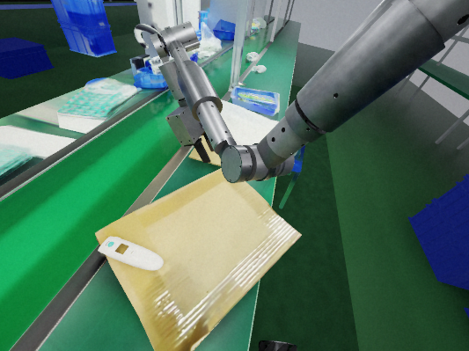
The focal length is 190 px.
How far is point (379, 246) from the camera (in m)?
1.511
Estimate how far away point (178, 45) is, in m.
0.417
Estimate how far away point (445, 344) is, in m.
1.113
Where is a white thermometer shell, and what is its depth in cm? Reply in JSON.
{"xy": [139, 259], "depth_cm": 39.4}
